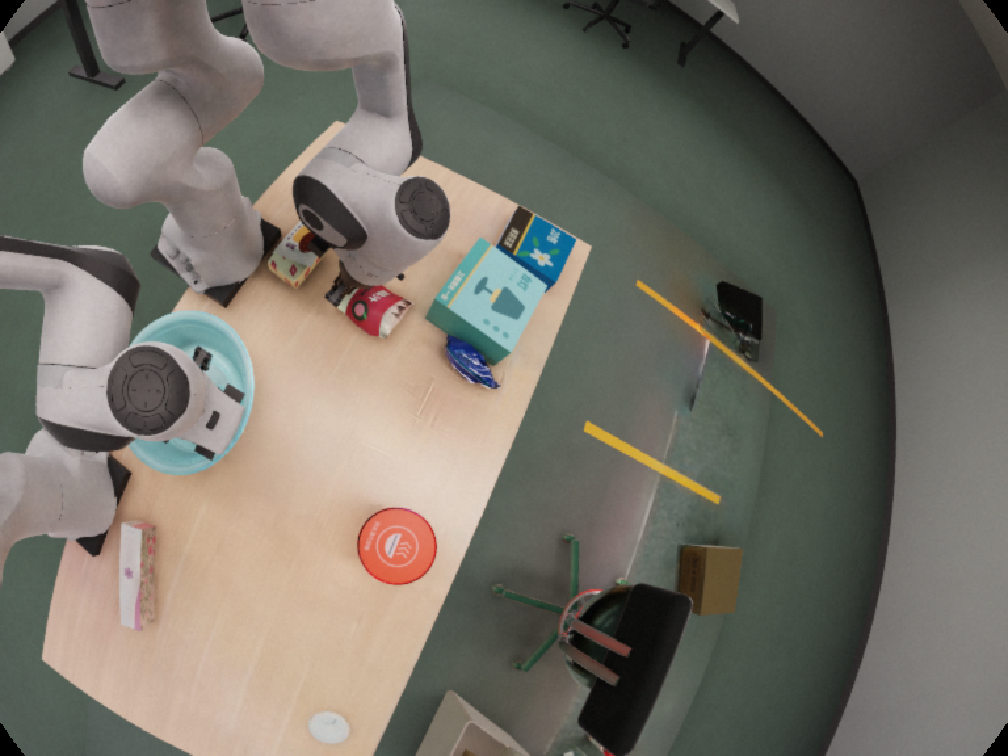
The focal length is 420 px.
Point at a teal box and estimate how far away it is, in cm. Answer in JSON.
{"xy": [445, 324], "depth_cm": 71.4}
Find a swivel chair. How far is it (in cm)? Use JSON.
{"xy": [639, 633], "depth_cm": 57.6}
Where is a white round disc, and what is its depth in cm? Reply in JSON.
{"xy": [323, 730], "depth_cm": 49.5}
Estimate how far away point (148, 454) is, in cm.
44.9
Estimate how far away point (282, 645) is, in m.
0.522
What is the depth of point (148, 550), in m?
0.456
